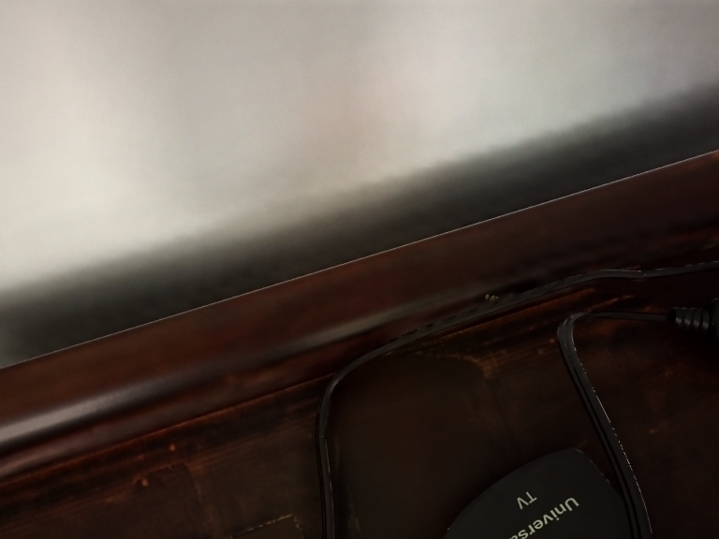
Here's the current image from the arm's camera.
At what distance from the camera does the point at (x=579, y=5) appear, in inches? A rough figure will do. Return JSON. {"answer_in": 10}
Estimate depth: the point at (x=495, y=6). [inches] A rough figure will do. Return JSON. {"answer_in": 9}
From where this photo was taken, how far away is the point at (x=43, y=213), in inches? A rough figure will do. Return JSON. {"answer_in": 9}
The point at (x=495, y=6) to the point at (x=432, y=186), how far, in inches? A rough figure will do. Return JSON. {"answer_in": 3}
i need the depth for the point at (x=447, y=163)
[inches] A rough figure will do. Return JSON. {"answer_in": 12}
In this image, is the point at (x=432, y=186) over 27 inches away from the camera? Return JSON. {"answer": false}
